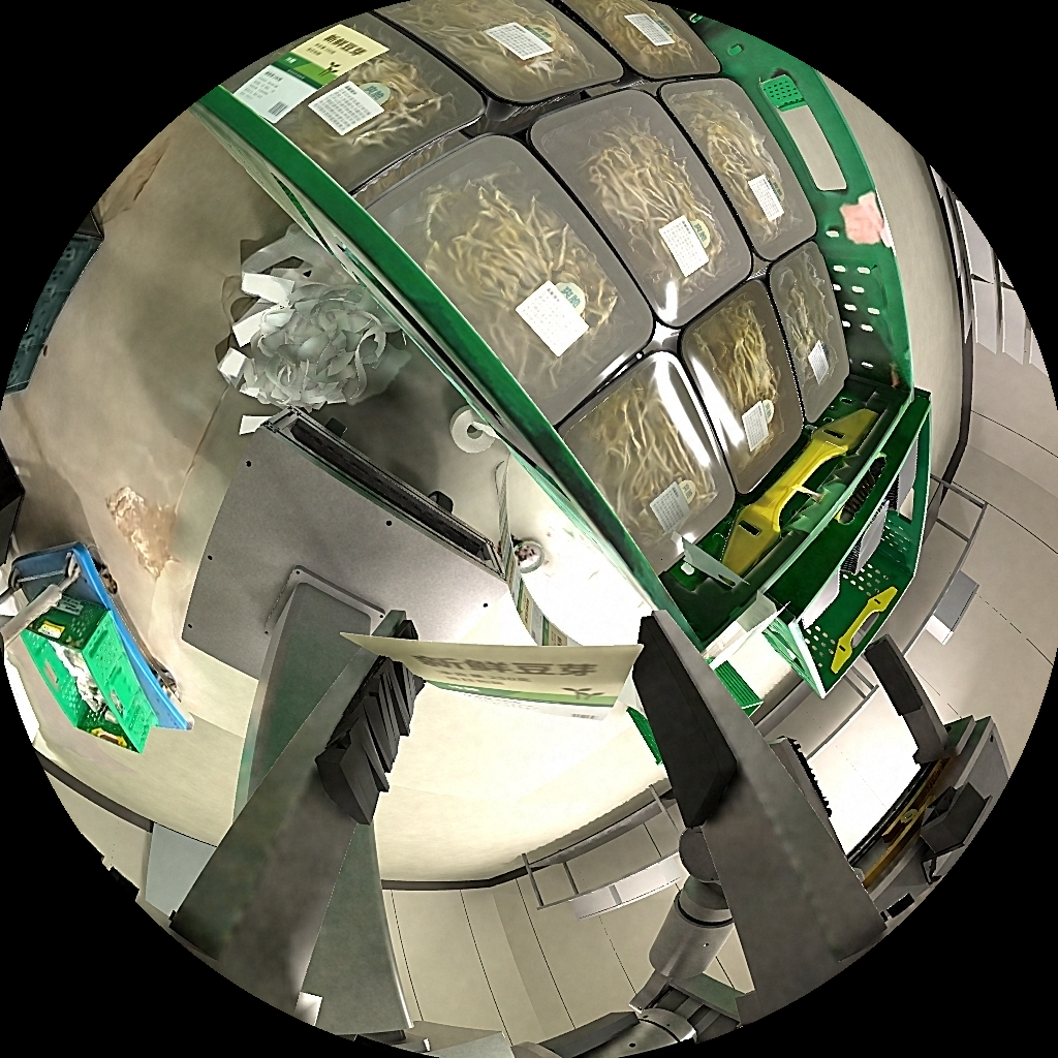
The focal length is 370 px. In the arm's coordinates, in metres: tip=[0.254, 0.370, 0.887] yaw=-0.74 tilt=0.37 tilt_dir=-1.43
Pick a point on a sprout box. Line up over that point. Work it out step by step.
Sprout box: at (748, 175)
Where the gripper would land: (424, 369)
Error right in the image ≈ 0.241 m
Error up in the image ≈ 0.243 m
Image right, in the arm's axes = (cos(yaw), sin(yaw)) = (cos(-0.74), sin(-0.74)) = (0.738, -0.674)
Image up, in the arm's axes = (-sin(yaw), cos(yaw)) = (0.674, 0.738)
Move = error right × image right + error up × image up = 0.241 × (0.738, -0.674) + 0.243 × (0.674, 0.738) = (0.342, 0.017) m
Goal = tip + move = (0.254, 0.370) + (0.342, 0.017) = (0.596, 0.387) m
Distance to move = √(0.342² + 0.017²) = 0.342 m
Lined up to begin with (within 0.02 m)? 0.342 ≥ 0.02, so no
